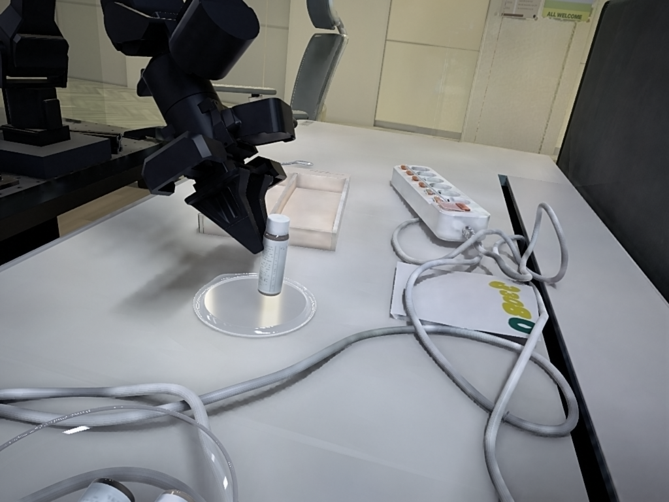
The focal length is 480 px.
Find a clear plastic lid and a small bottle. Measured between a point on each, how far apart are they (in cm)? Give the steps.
Clear plastic lid: pixel (227, 311), depth ≈ 46.3 cm
Small bottle: pixel (269, 266), depth ≈ 45.4 cm
Offset in the image plane ≈ 6.0 cm
Depth offset = 46.3 - 45.4 = 0.9 cm
Total distance = √(offset in the image plane² + depth offset²) = √(6.0² + 0.9²) = 6.1 cm
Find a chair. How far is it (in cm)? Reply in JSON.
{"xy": [314, 65], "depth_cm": 215.3}
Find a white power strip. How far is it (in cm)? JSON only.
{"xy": [461, 216], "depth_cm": 65.9}
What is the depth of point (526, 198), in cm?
95.2
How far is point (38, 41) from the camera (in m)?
0.618
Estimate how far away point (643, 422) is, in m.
0.388
